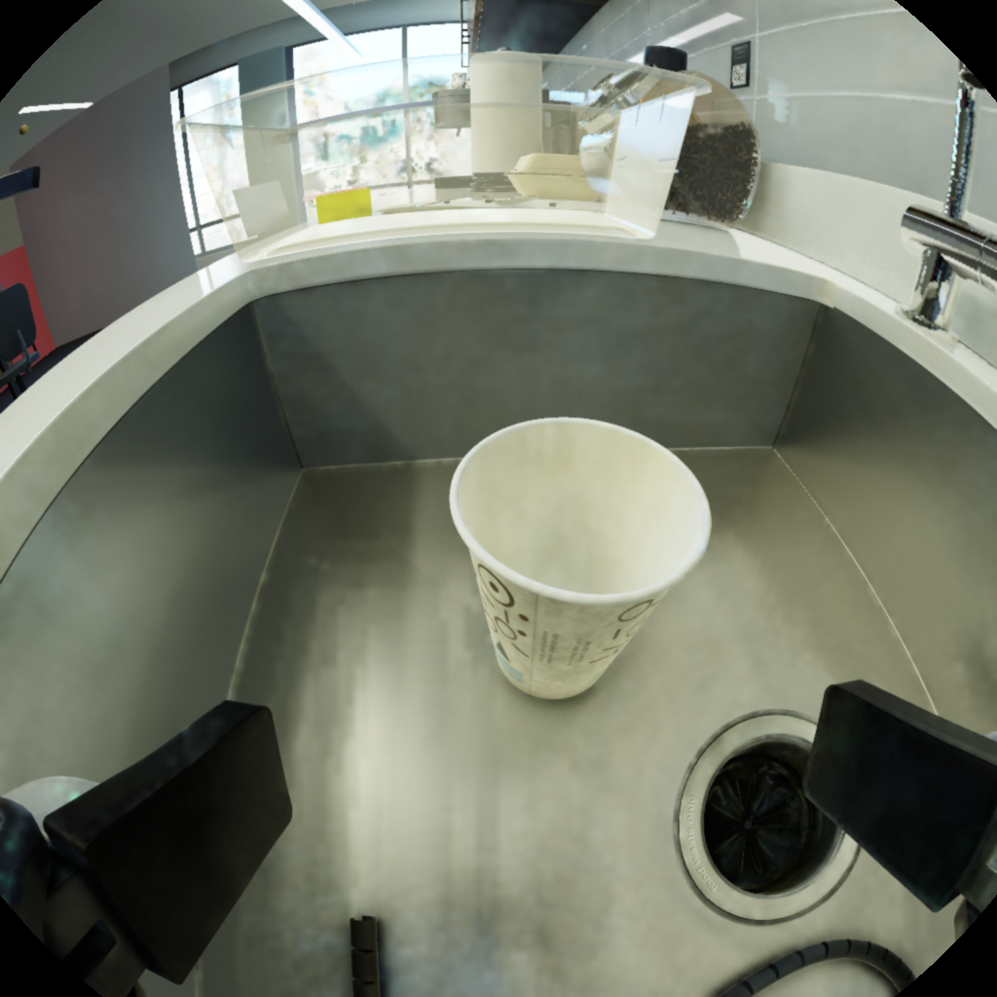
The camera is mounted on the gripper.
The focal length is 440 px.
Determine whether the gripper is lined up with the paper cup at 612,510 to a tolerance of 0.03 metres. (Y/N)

N.

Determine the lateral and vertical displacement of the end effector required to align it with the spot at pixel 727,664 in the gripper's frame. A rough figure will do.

The sideways and vertical offset from the gripper's axis to the spot at pixel 727,664 is 5 inches to the right and 2 inches down.

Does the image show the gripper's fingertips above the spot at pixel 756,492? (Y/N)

N.

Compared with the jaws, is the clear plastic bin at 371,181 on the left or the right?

Left, judging by the image.

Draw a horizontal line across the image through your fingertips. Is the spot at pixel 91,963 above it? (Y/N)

N.

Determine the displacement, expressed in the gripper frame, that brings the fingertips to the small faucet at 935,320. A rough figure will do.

Move 11 inches to the right, 6 inches up and 4 inches forward.

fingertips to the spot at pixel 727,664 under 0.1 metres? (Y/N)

N.

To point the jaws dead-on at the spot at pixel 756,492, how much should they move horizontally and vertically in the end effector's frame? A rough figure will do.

The alignment correction needed for the spot at pixel 756,492 in the gripper's frame is 8 inches to the right and 2 inches up.

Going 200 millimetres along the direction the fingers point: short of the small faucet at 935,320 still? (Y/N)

N.

